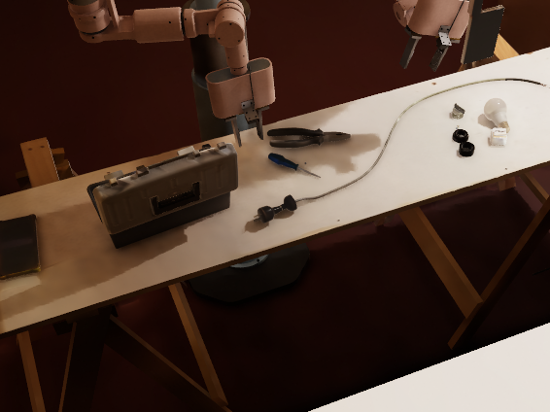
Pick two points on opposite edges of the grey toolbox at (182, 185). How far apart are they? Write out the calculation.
Actual size: about 31.4 cm
Endpoints: (99, 216), (237, 165)
Apparent size = sqrt((237 - 99)^2 + (216 - 165)^2) = 147 px
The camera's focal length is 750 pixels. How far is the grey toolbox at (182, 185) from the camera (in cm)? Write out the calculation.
Depth = focal length * actual size / apparent size = 750 * 31.4 / 147 = 160.2 cm
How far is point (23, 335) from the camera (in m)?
2.276
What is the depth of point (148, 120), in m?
3.269
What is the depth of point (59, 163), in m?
2.046
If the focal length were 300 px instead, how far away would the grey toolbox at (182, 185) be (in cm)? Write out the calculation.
Depth = focal length * actual size / apparent size = 300 * 31.4 / 147 = 64.1 cm
